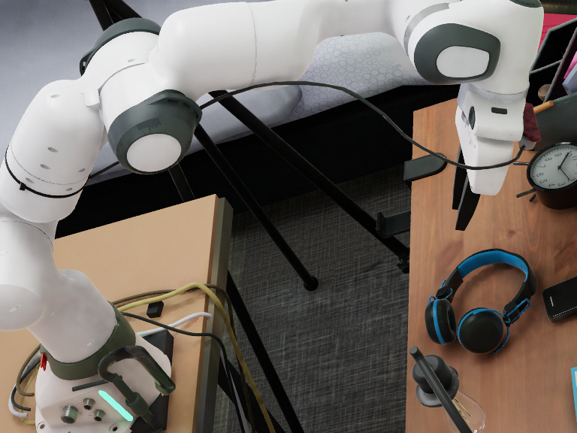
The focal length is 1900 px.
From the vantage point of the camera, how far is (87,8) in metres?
4.09

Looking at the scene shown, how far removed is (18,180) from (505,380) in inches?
27.50

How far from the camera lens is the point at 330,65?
3.71 metres

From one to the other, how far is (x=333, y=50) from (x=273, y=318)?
607 millimetres

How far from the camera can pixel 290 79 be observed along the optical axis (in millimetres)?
2374

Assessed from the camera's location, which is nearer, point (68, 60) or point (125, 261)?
point (125, 261)

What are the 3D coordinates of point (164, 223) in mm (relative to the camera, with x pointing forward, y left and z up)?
(3036, 198, -11)

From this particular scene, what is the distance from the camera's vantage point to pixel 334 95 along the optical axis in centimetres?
377.1

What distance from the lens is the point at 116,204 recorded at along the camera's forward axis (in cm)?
407.2

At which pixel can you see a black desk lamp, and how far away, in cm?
(440, 376), 210.0 cm

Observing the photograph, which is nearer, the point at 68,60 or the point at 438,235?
the point at 438,235

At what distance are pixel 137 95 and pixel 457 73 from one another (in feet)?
1.35

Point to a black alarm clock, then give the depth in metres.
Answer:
[558, 187], 2.660 metres

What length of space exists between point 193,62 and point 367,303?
62.75 inches

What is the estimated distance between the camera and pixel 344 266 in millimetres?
3956

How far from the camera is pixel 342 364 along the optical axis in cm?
377.9

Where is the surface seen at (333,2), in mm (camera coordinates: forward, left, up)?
(2455, -58, 276)

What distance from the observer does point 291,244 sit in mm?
4077

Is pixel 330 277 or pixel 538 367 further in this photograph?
pixel 330 277
